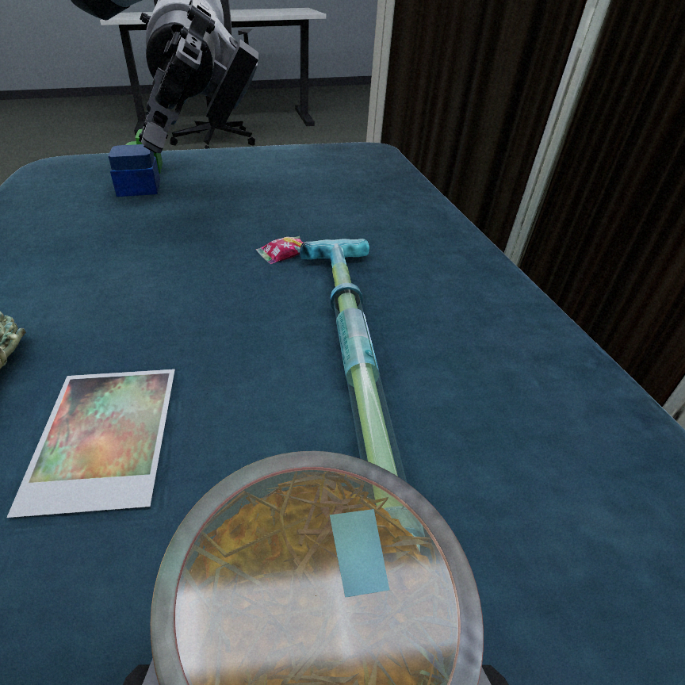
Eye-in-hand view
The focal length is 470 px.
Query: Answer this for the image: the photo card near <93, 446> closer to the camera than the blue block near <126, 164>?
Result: yes
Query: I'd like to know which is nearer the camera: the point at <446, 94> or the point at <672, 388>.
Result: the point at <672, 388>
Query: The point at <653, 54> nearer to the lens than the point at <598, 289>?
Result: yes
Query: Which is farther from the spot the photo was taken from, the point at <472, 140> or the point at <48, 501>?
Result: the point at <472, 140>
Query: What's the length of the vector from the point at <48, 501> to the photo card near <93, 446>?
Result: 4.9 cm
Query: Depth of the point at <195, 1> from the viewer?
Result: 49.0 cm
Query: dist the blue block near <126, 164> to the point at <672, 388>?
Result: 98.8 cm
